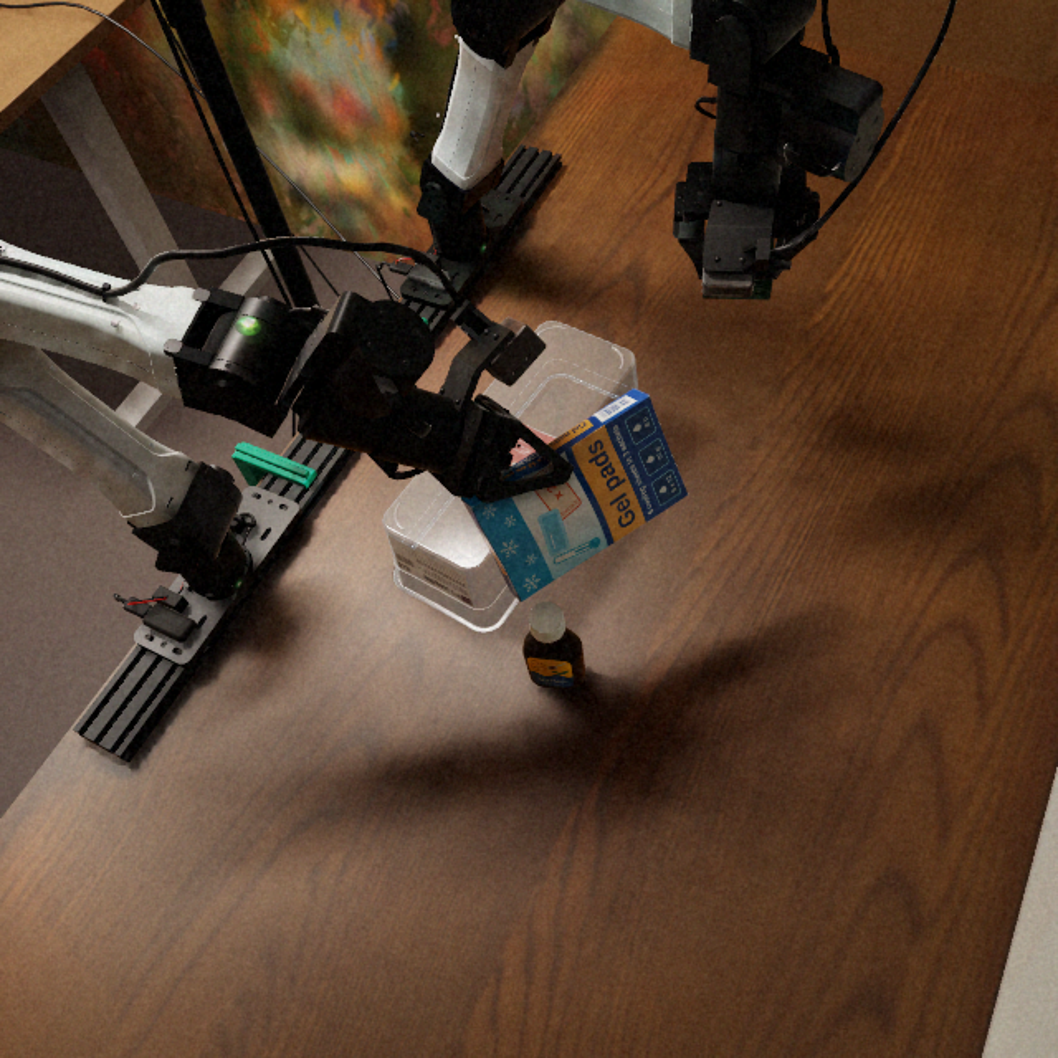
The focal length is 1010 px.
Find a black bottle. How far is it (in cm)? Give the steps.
Position in the image: (567, 657)
Edges: (525, 663), (583, 655)
Span in pixels = √((583 - 525)² + (663 - 655)²) = 59 px
True span ≈ 5.2 cm
Distance from the camera = focal length × true span / span in pixels = 1010 × 5.2 / 59 = 89.0 cm
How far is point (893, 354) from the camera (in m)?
1.097
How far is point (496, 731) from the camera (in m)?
0.915
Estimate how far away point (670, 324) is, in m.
1.157
